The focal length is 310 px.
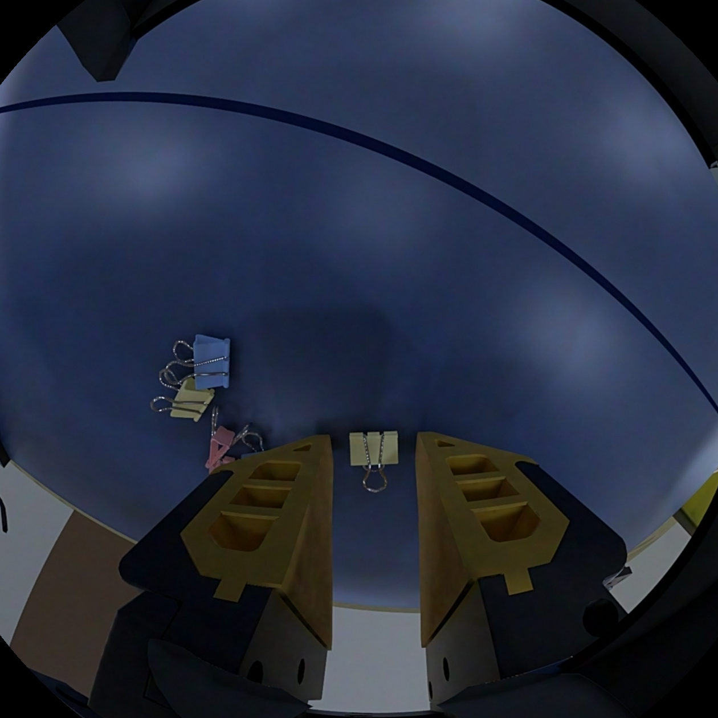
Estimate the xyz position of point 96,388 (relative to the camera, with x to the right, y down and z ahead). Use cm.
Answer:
(-10.2, 1.1, 9.0)

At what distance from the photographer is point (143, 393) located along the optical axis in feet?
0.297

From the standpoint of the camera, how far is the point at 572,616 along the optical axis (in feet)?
0.075

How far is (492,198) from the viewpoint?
61mm

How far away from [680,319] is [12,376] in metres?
0.304

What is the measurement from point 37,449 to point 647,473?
0.378 m

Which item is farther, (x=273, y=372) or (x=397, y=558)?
(x=397, y=558)

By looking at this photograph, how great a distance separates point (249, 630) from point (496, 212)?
0.087 metres

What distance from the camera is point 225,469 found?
0.066m

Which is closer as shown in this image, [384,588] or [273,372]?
[273,372]

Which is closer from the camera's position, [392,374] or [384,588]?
[392,374]

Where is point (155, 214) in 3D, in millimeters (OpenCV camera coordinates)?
(-52, -37, 62)

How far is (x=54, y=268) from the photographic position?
0.066m

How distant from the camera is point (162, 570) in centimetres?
3.1

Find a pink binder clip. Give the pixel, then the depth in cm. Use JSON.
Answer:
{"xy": [224, 436], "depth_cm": 8.9}

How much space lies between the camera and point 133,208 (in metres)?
0.061

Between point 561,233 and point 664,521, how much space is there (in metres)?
0.328

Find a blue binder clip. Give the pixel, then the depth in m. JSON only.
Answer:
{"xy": [208, 371], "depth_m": 0.079}

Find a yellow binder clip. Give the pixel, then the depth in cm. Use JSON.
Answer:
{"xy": [360, 447], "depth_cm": 9.2}

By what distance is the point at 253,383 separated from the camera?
8.7 centimetres
